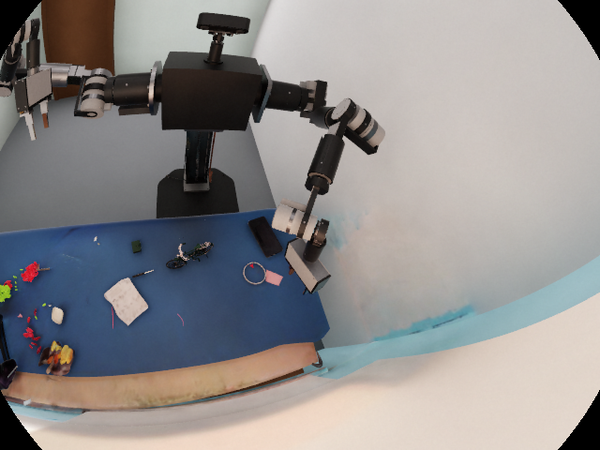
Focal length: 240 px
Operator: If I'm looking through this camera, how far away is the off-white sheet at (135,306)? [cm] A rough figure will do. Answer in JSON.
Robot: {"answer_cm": 60}
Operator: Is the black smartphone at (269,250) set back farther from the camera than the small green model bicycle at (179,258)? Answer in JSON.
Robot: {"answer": true}
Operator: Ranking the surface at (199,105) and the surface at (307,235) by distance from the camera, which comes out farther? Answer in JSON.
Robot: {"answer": "surface at (199,105)"}
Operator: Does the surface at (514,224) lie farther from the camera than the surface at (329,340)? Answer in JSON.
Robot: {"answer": false}
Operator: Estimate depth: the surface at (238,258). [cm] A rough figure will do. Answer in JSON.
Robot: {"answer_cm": 84}
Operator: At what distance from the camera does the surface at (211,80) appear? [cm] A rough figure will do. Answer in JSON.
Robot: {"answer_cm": 62}
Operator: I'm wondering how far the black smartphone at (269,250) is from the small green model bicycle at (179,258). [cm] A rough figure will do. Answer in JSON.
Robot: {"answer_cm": 34}
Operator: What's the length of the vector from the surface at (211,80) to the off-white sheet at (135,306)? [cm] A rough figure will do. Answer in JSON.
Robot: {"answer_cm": 77}
